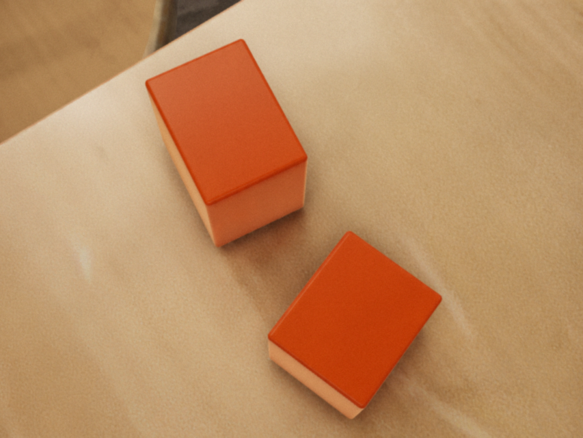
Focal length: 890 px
Prompt: Relative to the camera, is the surface at (x=273, y=86) farther off than the orange-red block at (x=370, y=306)?
Response: yes

Prompt: From the camera, how far is the surface at (x=564, y=248) (millimeters)?
Response: 243 mm

Prompt: How much farther off is the surface at (x=324, y=87) than the surface at (x=332, y=396) (millimeters)?
Response: 44 mm

Prompt: How far is the surface at (x=74, y=343) from me, looking through this camera (millimeters)?
Response: 234 mm

Prompt: how far between the surface at (x=181, y=260) and the orange-red block at (x=370, y=306)
Measure in millimeters.
Response: 61 mm

Prompt: Guess how far the surface at (x=577, y=336) is from the lens. Measure in millimeters.
Response: 236 mm

Prompt: Tell me the distance between the surface at (x=332, y=396) and the surface at (x=577, y=336). Measure in millimeters.
Response: 71 mm

Prompt: What depth would a depth sensor at the camera report for the surface at (x=181, y=260) (millimeters)?
Response: 241 mm

